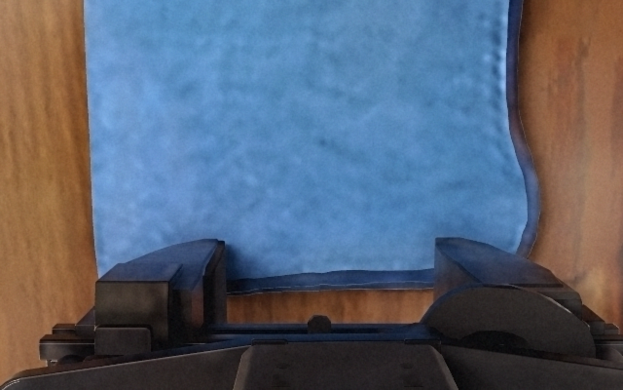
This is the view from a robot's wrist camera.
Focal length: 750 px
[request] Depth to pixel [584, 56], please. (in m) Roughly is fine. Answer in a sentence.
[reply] By my estimate, pixel [584, 56] is 0.17 metres from the camera.
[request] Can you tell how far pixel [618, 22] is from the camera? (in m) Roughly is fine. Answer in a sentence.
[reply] Pixel [618, 22] is at a depth of 0.17 metres.
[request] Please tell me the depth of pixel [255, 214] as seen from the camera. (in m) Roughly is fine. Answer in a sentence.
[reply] The camera depth at pixel [255, 214] is 0.17 metres.
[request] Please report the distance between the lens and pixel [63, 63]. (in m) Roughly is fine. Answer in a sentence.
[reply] From the lens, pixel [63, 63] is about 0.18 metres away.
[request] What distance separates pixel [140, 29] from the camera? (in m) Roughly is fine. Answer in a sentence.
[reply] The distance from the camera to pixel [140, 29] is 0.17 metres.
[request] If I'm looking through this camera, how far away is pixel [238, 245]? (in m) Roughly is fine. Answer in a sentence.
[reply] The camera depth at pixel [238, 245] is 0.17 metres.
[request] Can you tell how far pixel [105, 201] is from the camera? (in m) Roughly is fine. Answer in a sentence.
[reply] Pixel [105, 201] lies at roughly 0.17 metres from the camera.
